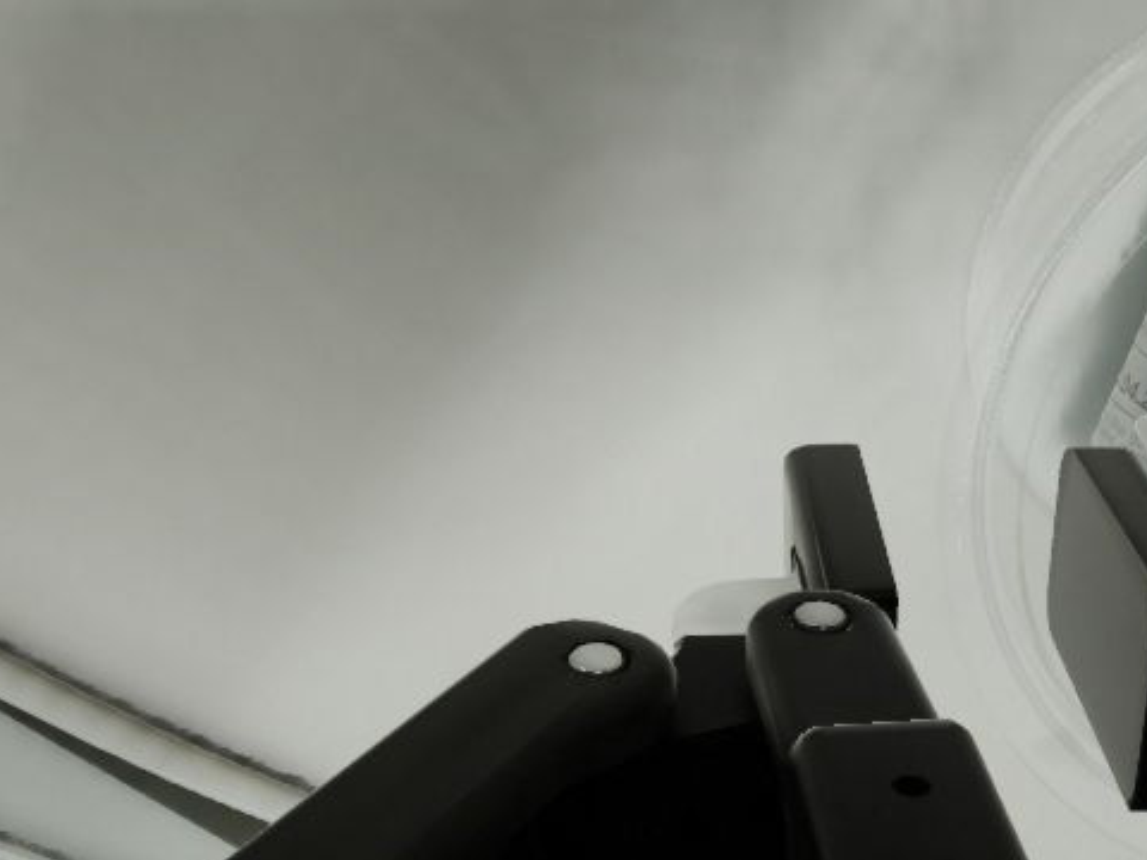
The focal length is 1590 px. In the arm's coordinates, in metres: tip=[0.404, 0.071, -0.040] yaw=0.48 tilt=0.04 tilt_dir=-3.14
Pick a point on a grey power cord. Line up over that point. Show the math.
Grey power cord: pixel (39, 696)
Where the gripper would land: (929, 454)
Gap right in the picture: about -0.151 m
Gap up in the picture: about -0.076 m
Picture right, in the arm's axes = (cos(yaw), sin(yaw)) = (cos(0.48), sin(0.48)) = (0.887, 0.462)
Picture up, in the arm's axes = (-sin(yaw), cos(yaw)) = (-0.462, 0.887)
Move = gap right * picture right + gap up * picture up = -0.151 * (0.887, 0.462) + (-0.076) * (-0.462, 0.887) = (-0.099, -0.137) m
Target = tip + move = (0.404, 0.071) + (-0.099, -0.137) = (0.305, -0.066) m
Distance to move = sqrt((-0.099)^2 + (-0.137)^2) = 0.169 m
Lined up before moving (within 0.02 m)? 0.169 >= 0.02, so no
